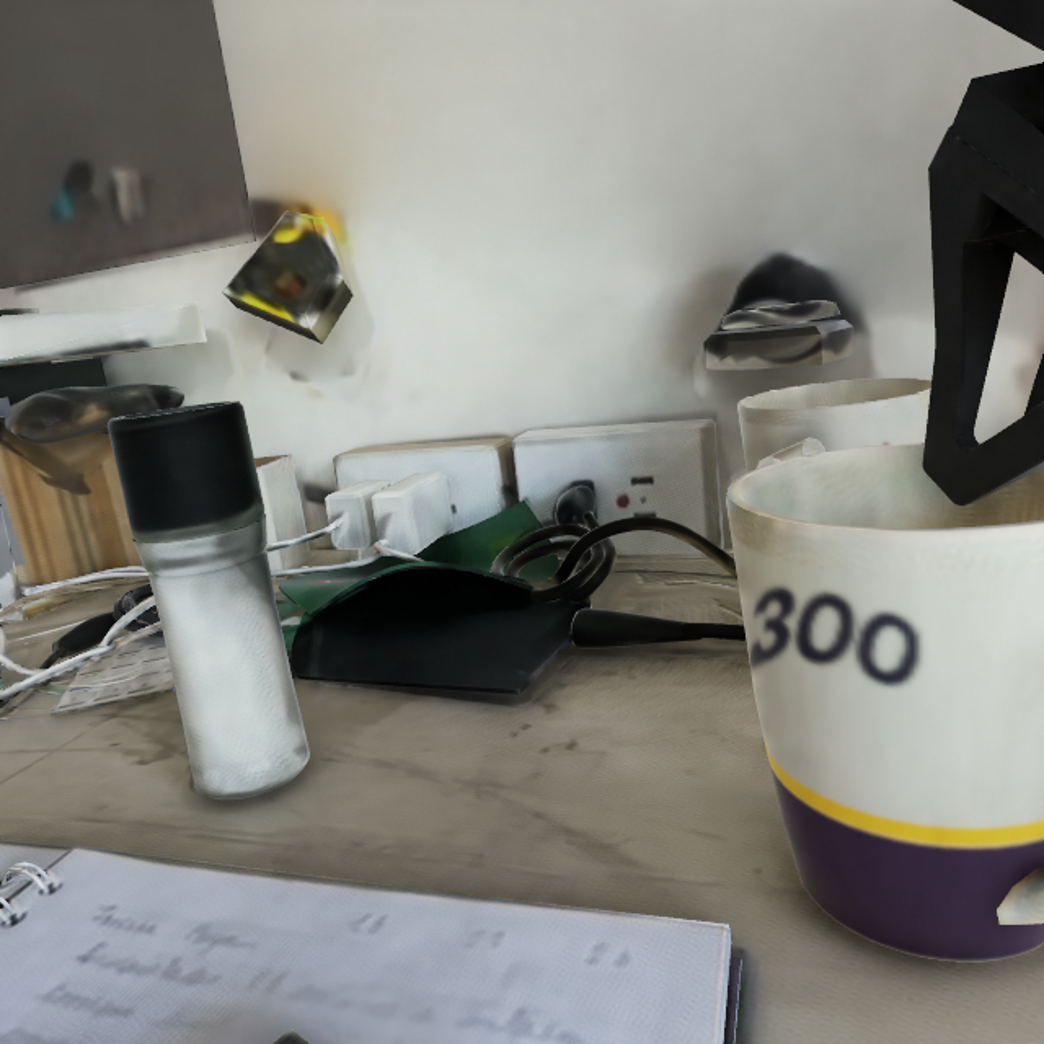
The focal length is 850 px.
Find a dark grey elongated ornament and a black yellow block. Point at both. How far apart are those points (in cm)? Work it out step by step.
Dark grey elongated ornament: pixel (61, 420), depth ~ 52.2 cm
Black yellow block: pixel (283, 278), depth ~ 52.8 cm
Gap in the image plane ~ 16.1 cm
Depth gap = 52.8 - 52.2 = 0.6 cm
Total distance = sqrt(gap in the image plane**2 + depth gap**2) = sqrt(16.1**2 + 0.6**2) = 16.1 cm
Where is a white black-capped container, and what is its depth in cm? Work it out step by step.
Pixel: (263, 725)
Edge pixels: (200, 536), (249, 797)
Size in the image = sqrt((249 - 200)**2 + (797 - 536)**2) = 266 px
Actual size ~ 9.3 cm
Distance = focal length * actual size / size in the image = 850 * 9.3 / 266 = 29.7 cm
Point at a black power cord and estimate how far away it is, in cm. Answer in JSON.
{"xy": [596, 557], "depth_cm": 43.4}
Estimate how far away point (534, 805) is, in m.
0.27
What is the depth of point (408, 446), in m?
0.58
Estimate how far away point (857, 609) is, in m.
0.17
